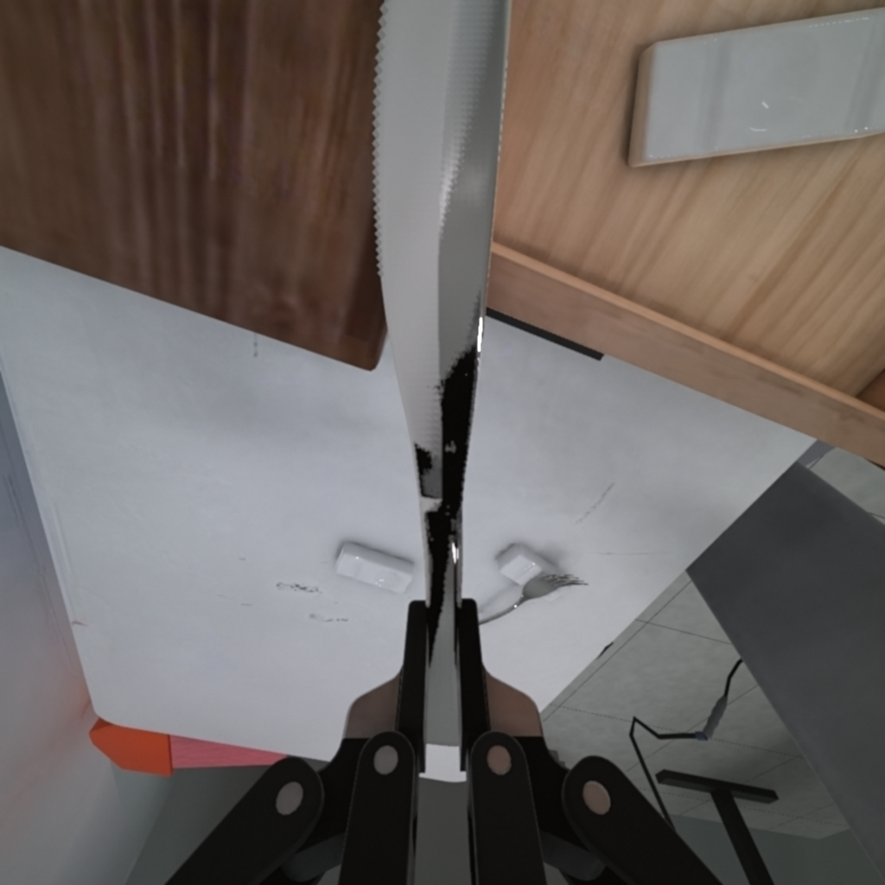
**Question:** how far is the white block at 801,67 in front of gripper along the direction its pointing
Report lengths in metres. Reply in plain English.
**Answer:** Approx. 0.115 meters.

**Question:** Tell me how to nudge the arm so it's aiming right at the white block at 801,67. Report lengths in metres. Reply in plain English.
**Answer:** It needs 0.138 meters to the right and 0.166 meters up.

**Question:** How much does the wrist need to advance for the fingertips to be even with the silver fork at 528,592? Report lengths in metres. Reply in plain English.
**Answer:** 0.169 meters from the fingertips.

**Question:** In this picture, the silver fork at 528,592 is left of the gripper or right? Reply in plain English.
**Answer:** I'd say right.

